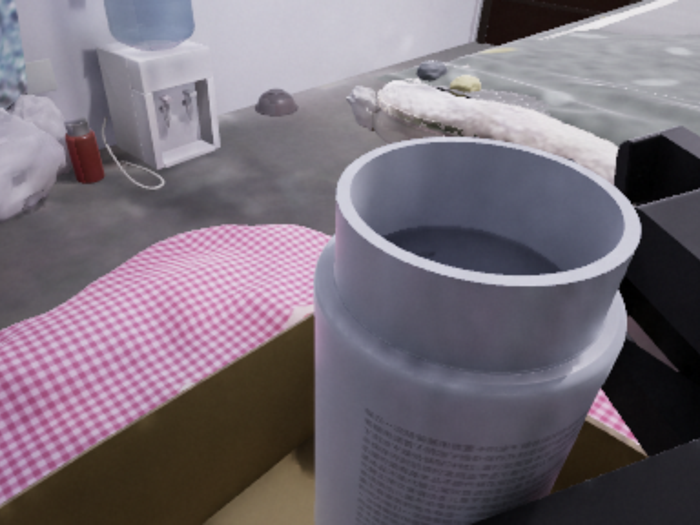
[request] how far behind the white supplement bottle near 432,400, depth-wise, is pixel 146,154?
[reply] In this image, pixel 146,154 is behind the white supplement bottle near 432,400 by roughly 1.51m.
[request] What is the true 3D distance from pixel 146,154 to the white supplement bottle near 432,400?
[reply] From pixel 146,154 to the white supplement bottle near 432,400 it is 1.67m.
[request] What's the range from the camera to pixel 113,139?
[reply] The estimated depth of pixel 113,139 from the camera is 1.70m.
